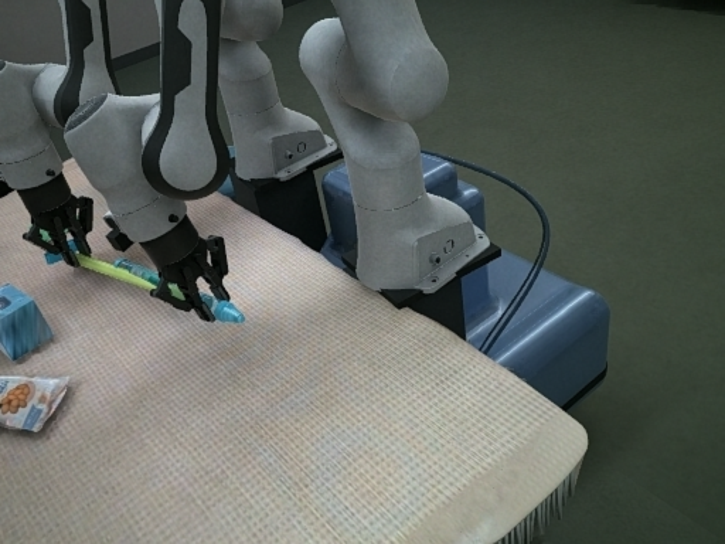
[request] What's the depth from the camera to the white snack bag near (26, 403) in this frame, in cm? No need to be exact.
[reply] Roughly 97cm.
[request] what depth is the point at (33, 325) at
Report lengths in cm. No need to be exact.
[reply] Roughly 109cm.
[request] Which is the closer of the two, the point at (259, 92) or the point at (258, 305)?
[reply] The point at (258, 305).
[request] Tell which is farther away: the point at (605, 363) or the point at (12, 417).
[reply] The point at (605, 363).
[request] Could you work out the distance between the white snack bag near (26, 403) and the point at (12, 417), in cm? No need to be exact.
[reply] Roughly 3cm.
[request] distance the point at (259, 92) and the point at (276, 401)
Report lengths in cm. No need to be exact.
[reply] Roughly 67cm.
